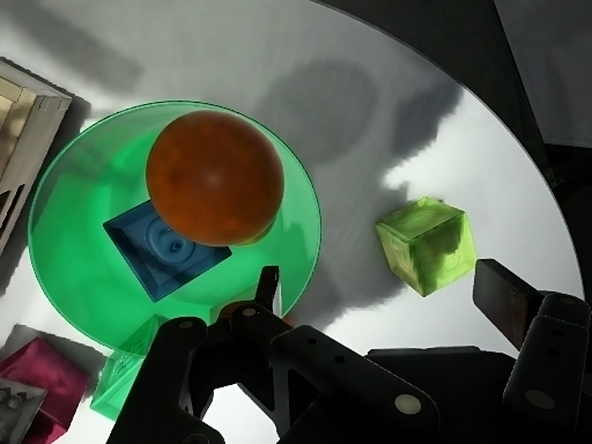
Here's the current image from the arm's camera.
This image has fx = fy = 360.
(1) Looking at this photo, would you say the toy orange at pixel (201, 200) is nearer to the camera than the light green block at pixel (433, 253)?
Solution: yes
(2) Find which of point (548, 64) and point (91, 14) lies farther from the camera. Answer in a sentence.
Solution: Of point (548, 64) and point (91, 14), the one sitting further away is point (548, 64).
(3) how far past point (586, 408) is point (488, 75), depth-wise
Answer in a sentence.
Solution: Seen from the camera, point (488, 75) lies further off than point (586, 408) by about 103.4 cm.
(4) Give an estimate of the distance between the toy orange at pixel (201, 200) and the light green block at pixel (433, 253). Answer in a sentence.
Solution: The toy orange at pixel (201, 200) and the light green block at pixel (433, 253) are 19.7 cm apart.
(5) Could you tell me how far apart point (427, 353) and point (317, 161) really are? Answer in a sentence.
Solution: The direct distance between point (427, 353) and point (317, 161) works out to 21.3 cm.
